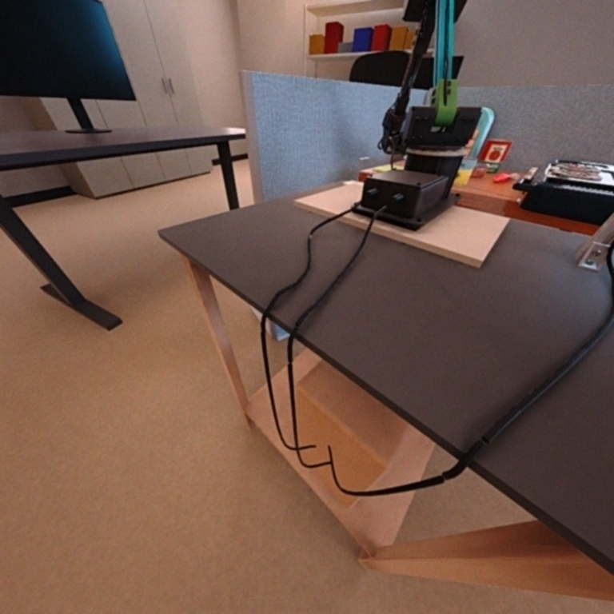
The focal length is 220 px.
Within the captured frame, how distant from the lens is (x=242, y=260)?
0.274 meters

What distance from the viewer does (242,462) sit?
71.7 centimetres

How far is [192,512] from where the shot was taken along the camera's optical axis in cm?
62.6

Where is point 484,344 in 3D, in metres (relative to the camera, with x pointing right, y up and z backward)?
(0.146, -0.031, -0.184)

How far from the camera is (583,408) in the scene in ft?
0.478

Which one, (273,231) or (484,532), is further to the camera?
(273,231)

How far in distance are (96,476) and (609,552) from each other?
3.443 feet

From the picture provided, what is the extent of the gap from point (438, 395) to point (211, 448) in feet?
2.716

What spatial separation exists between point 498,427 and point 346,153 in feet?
2.804

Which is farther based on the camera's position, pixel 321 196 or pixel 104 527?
pixel 104 527

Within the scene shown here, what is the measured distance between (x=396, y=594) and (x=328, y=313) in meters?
0.770

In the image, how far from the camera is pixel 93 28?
106.7 cm

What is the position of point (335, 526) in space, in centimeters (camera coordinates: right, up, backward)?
(7.8, -60.0, -61.3)

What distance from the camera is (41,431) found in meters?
0.769

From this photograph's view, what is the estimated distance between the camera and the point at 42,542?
576mm

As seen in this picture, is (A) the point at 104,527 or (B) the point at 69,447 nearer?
(A) the point at 104,527

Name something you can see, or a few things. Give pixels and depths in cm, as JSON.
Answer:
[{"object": "tomato sauce can", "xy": [495, 153], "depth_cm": 66.1}, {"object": "toy stove", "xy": [570, 185], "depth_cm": 43.7}]

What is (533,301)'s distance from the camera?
22.8 centimetres
